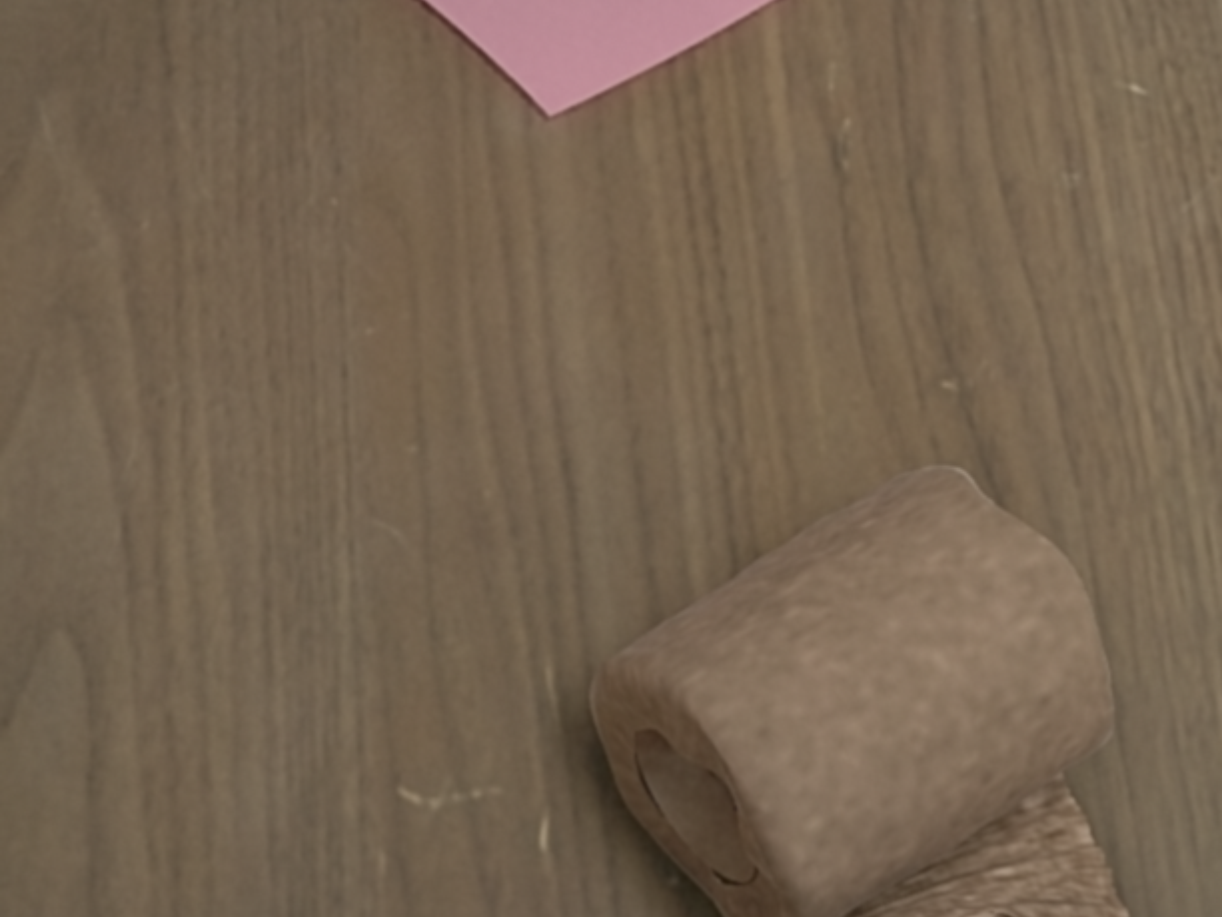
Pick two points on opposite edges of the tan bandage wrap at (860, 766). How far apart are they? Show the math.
Actual size ≈ 9.2 cm
Opposite edges: (625, 801), (1111, 730)
Apparent size = √((1111 - 625)² + (801 - 730)²) = 491 px
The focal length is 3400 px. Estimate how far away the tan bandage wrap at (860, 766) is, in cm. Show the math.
Distance from the camera = focal length × actual size / apparent size = 3400 × 9.2 / 491 = 63.7 cm
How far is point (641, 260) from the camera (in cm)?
71.6
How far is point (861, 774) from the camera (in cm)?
58.7
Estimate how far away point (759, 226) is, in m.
0.72
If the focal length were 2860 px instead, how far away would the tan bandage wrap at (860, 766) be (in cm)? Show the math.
Distance from the camera = focal length × actual size / apparent size = 2860 × 9.2 / 491 = 53.6 cm
